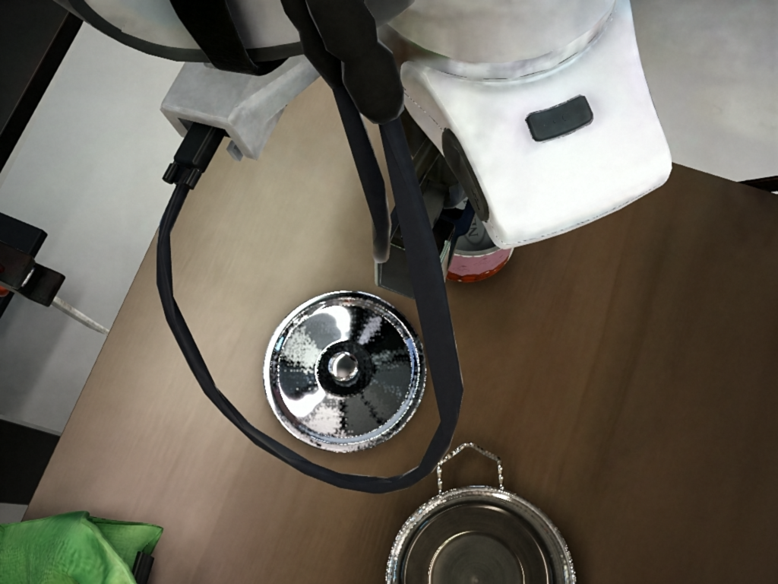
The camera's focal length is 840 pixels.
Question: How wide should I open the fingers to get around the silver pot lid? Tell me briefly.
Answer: Roughly 9.8 cm.

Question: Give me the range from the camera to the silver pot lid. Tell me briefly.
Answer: 50.1 cm, roughly.

